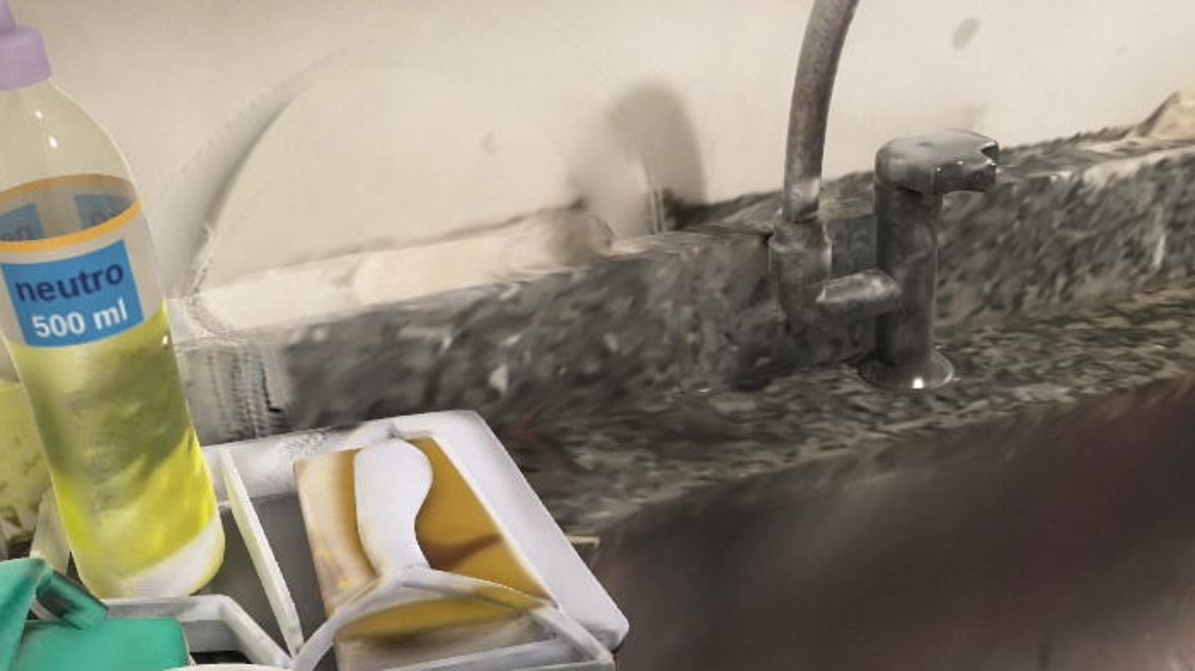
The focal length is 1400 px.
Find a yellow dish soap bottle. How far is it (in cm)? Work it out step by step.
Location: (91, 292)
Endpoints: (14, 366), (166, 315)
Span in pixels = √((166 − 14)² + (366 − 315)²) = 160 px
Physical span ≈ 5.7 cm
Distance = focal length × physical span / span in pixels = 1400 × 5.7 / 160 = 49.9 cm
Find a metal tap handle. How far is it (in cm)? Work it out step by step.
Location: (941, 157)
Endpoints: (874, 162), (998, 162)
Span in pixels = 998 − 874 = 124 px
Physical span ≈ 5.2 cm
Distance = focal length × physical span / span in pixels = 1400 × 5.2 / 124 = 58.7 cm
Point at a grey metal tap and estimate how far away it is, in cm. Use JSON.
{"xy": [894, 286], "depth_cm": 64.9}
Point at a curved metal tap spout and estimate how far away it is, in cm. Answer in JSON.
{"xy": [817, 55], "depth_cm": 56.4}
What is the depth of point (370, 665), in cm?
50.1
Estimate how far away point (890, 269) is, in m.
0.65
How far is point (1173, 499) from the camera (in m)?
0.70
